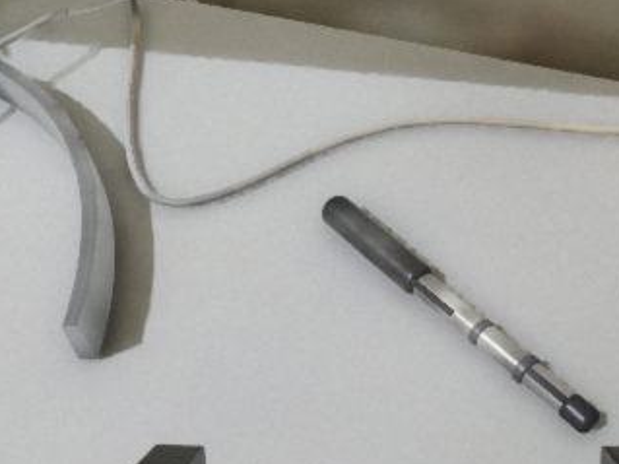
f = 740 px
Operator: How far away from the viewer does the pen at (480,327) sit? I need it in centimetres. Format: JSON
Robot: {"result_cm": 25.7}
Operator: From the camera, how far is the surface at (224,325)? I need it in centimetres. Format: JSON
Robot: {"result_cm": 28.4}
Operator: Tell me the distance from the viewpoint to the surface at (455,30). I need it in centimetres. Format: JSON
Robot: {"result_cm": 42.0}
